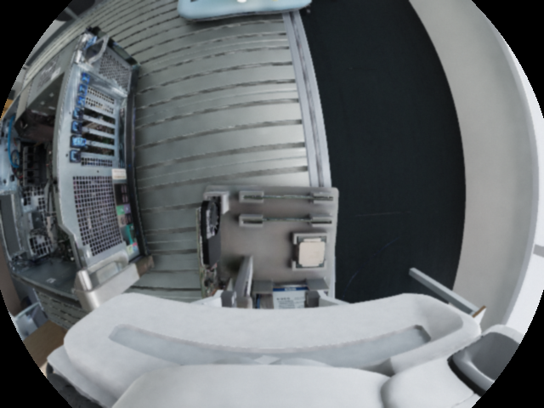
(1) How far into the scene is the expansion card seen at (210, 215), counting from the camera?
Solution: 25.1 centimetres
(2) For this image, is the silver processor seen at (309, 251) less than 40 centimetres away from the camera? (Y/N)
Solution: Y
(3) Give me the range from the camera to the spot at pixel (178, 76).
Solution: 28.7 centimetres
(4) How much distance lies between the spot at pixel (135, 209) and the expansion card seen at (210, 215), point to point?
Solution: 16.7 centimetres
